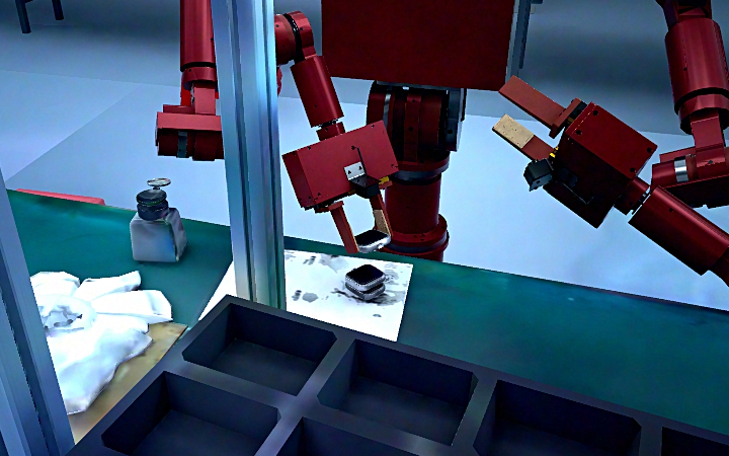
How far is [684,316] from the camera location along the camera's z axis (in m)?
1.014

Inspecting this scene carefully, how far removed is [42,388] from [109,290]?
591mm

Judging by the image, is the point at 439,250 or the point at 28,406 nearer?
the point at 28,406

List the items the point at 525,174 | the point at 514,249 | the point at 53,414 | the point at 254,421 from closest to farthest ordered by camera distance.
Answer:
the point at 254,421 → the point at 53,414 → the point at 525,174 → the point at 514,249

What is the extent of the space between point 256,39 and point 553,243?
7.173ft

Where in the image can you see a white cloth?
(48, 303)

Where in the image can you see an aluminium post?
(257, 106)

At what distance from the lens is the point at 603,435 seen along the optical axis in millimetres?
405

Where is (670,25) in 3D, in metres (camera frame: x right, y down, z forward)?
(0.444, -0.293, 1.055)

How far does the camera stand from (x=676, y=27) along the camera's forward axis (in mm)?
1015

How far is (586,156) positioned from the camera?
0.677 metres

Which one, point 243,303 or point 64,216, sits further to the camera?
point 64,216

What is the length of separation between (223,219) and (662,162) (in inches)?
80.75

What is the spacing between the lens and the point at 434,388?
1.435 ft

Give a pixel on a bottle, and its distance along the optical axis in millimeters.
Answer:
(154, 238), 1083 millimeters

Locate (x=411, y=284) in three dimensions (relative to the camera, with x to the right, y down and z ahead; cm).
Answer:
(6.9, 8.2, 107.0)

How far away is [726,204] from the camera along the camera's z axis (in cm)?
91.6

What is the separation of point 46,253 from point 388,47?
61.4cm

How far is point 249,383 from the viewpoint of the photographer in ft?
1.356

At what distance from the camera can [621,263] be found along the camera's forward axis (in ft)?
8.401
